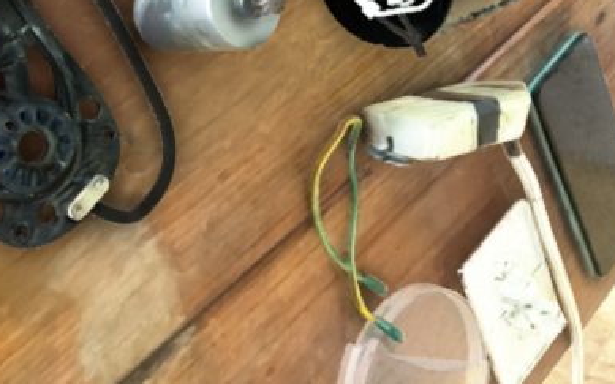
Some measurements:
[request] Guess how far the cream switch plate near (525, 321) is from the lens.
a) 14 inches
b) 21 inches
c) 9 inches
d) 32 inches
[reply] b
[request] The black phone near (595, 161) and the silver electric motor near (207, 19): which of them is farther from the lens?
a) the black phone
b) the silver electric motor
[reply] a
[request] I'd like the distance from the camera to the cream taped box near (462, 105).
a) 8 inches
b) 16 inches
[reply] b
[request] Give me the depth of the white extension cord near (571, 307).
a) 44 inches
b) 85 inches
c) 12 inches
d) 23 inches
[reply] d
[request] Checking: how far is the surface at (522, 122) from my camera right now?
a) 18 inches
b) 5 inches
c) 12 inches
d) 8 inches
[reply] a
